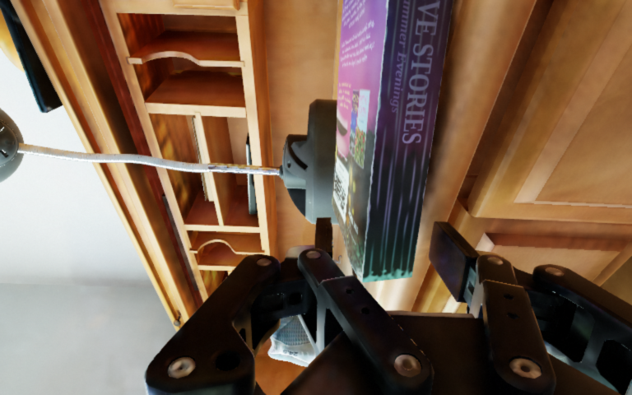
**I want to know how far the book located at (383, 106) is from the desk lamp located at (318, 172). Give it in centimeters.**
24.1 centimeters

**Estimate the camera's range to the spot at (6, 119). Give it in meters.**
0.401 meters

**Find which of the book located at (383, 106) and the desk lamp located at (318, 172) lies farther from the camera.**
the desk lamp

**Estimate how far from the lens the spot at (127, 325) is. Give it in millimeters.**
1087 millimeters

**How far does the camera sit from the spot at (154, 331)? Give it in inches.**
42.4 inches

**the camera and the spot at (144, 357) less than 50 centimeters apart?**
no

